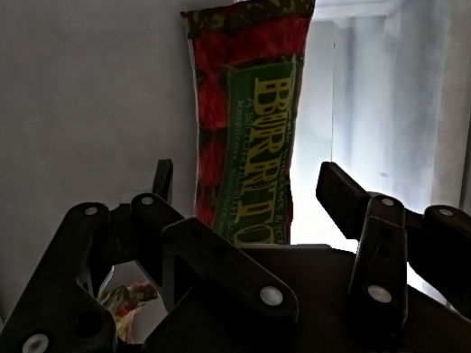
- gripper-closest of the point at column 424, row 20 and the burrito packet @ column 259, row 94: the burrito packet @ column 259, row 94
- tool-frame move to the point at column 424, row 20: right: 0.210 m, up: 0.078 m, forward: 0.165 m
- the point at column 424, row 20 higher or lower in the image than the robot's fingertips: higher
